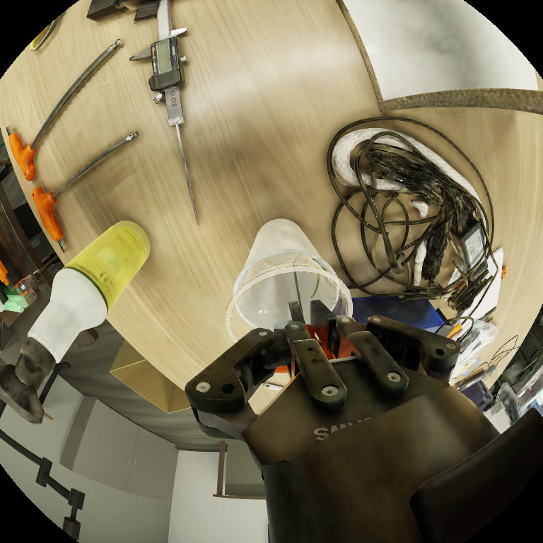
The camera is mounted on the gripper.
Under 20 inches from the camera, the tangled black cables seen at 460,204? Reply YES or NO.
YES
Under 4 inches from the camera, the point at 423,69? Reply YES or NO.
NO
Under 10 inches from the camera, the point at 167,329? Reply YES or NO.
NO
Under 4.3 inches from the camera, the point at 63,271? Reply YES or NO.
NO
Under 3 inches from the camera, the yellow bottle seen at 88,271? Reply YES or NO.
NO
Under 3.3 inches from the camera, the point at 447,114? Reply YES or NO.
NO
